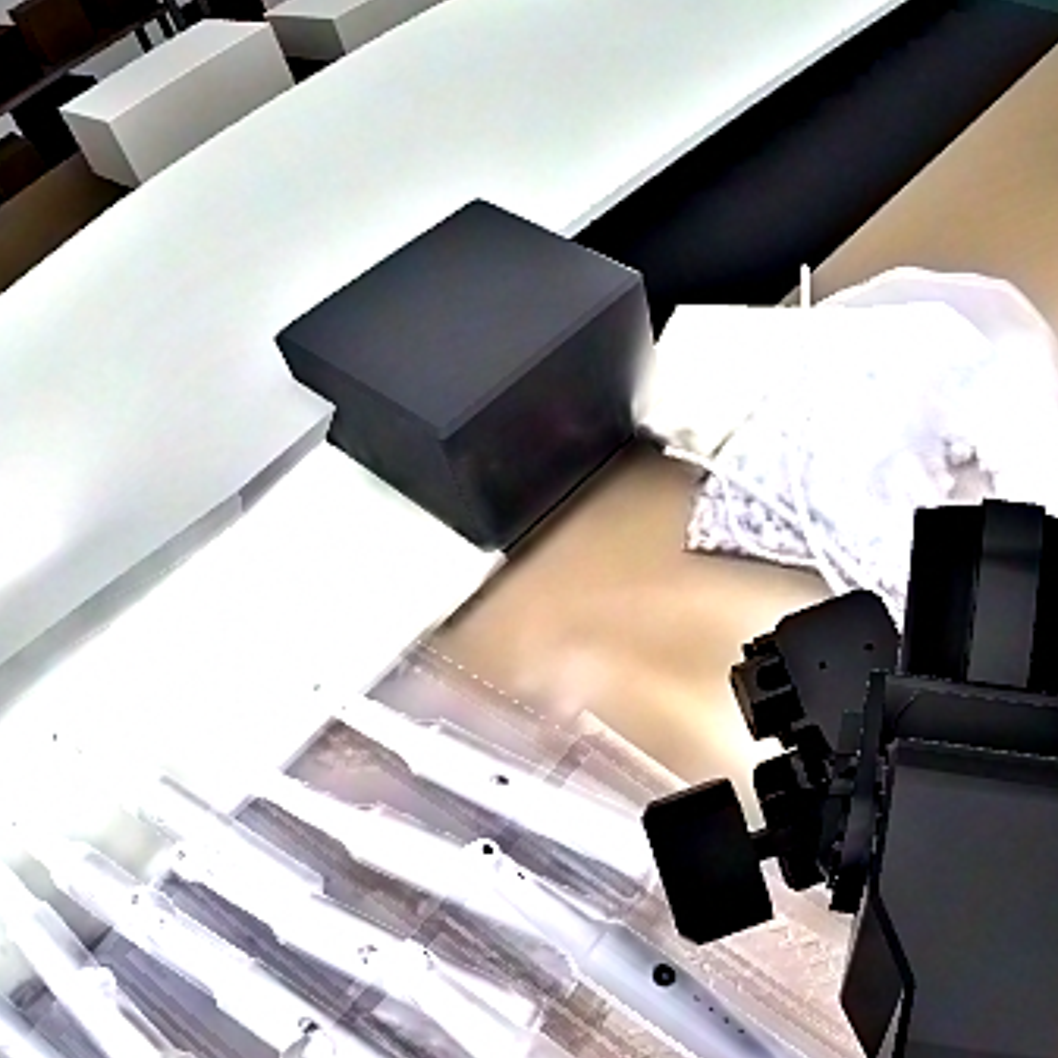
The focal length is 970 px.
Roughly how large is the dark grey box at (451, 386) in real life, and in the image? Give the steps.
True size ≈ 20.7 cm
Endpoints: (364, 465), (599, 254)
Size in the image = √((599 - 364)² + (465 - 254)²) = 316 px
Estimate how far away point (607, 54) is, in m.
0.844
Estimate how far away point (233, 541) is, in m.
0.661
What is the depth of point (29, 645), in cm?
57.9
